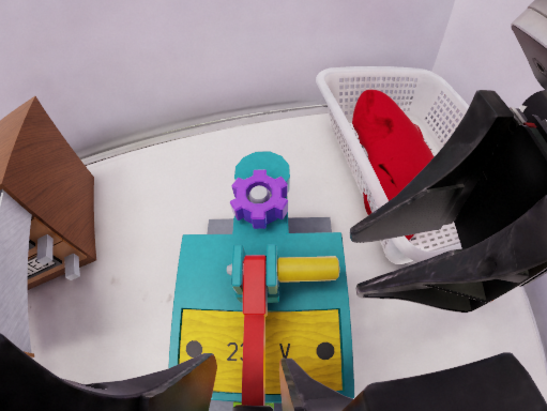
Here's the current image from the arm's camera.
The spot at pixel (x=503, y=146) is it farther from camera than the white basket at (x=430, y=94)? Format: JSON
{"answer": false}
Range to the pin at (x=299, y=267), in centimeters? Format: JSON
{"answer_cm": 16.8}
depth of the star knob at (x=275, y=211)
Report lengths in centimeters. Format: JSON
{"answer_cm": 21.4}
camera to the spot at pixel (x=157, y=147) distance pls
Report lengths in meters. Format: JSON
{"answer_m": 0.478}
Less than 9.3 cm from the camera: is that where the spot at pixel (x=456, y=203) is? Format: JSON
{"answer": false}
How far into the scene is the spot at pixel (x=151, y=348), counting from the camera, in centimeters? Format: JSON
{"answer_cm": 29.2}
